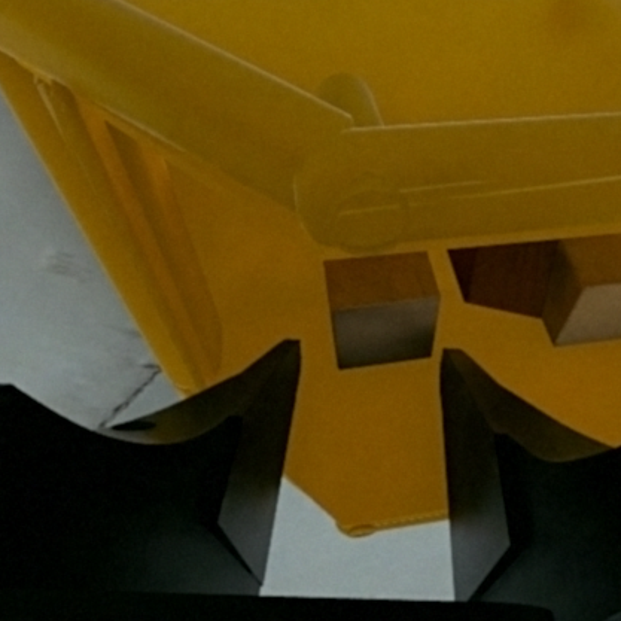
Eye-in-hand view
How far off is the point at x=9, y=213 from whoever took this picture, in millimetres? 148
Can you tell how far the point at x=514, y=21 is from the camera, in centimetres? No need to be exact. 9
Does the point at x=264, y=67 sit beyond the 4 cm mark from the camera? yes
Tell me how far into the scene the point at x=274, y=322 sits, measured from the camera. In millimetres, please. 174
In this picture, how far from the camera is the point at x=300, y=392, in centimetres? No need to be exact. 16
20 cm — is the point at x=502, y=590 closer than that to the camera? yes
